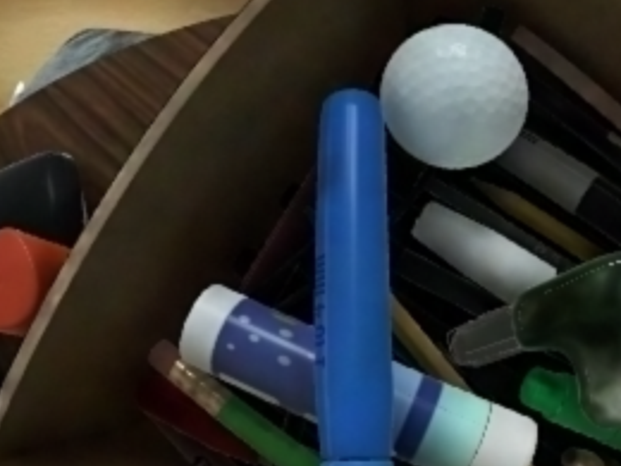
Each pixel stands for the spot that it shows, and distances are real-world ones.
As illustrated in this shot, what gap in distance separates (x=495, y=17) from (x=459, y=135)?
47mm

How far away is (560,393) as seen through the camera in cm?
14.2

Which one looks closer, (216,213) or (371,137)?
(371,137)

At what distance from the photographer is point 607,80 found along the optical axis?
0.153 meters

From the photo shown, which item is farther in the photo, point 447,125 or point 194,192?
point 194,192

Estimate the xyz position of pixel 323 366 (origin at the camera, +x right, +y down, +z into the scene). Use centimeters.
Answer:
(0.3, 2.8, 11.5)

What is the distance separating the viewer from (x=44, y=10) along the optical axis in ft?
5.145

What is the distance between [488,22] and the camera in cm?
15.4

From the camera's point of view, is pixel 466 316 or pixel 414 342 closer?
pixel 414 342

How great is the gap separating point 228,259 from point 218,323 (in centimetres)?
6.5

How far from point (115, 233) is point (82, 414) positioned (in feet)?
0.215

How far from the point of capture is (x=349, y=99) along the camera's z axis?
0.464 feet

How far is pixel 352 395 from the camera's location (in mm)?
109

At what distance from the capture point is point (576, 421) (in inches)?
5.54

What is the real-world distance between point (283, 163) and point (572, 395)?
124 mm

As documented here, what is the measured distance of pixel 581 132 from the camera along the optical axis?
160 millimetres

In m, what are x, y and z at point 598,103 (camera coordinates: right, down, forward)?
(0.087, -0.043, 0.152)
